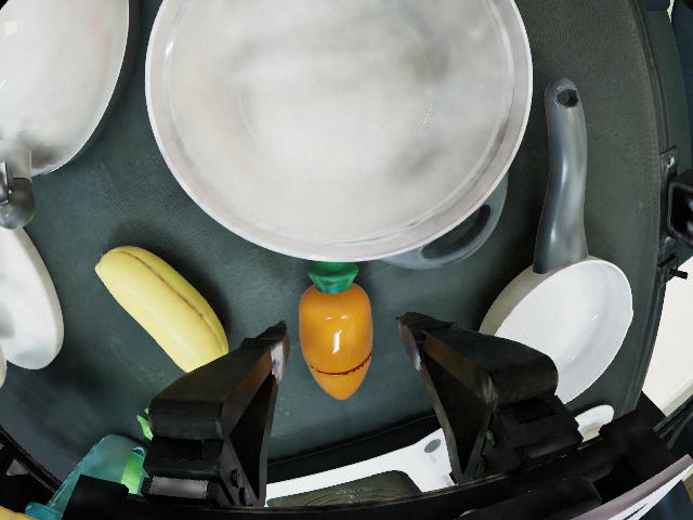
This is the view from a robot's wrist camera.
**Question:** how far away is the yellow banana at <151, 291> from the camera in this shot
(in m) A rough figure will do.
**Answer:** ~0.13 metres

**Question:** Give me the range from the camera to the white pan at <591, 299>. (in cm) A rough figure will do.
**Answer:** ~19 centimetres

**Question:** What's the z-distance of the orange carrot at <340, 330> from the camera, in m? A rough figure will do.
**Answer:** ~0.14 metres

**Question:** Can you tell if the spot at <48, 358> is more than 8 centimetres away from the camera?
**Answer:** yes

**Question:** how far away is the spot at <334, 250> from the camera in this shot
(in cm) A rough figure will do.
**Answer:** ~11 centimetres

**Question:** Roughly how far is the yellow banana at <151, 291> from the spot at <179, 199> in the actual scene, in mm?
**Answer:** ~46 millimetres

